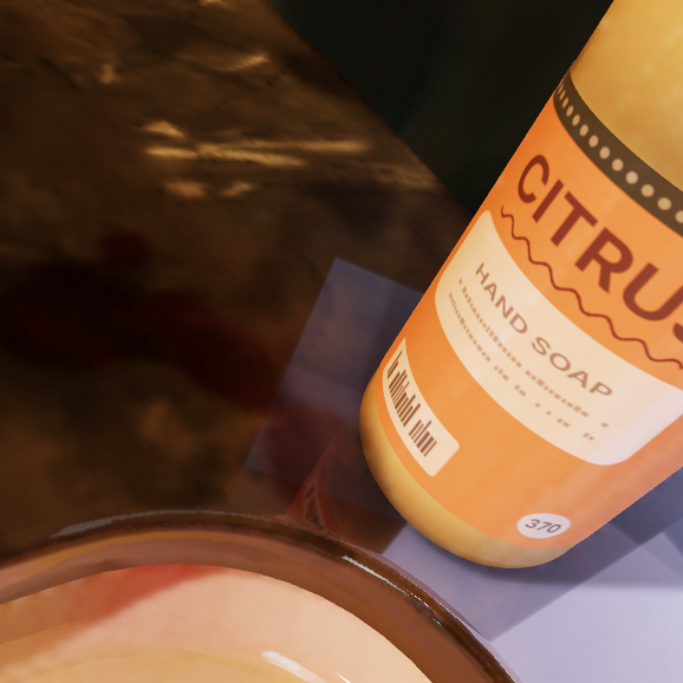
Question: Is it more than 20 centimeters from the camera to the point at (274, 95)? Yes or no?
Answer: Yes

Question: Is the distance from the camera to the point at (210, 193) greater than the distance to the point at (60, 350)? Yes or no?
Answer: Yes

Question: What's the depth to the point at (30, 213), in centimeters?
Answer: 18.0 centimeters

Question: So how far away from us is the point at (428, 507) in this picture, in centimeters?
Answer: 14.3 centimeters

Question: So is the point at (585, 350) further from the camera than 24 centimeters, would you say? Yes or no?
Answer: No

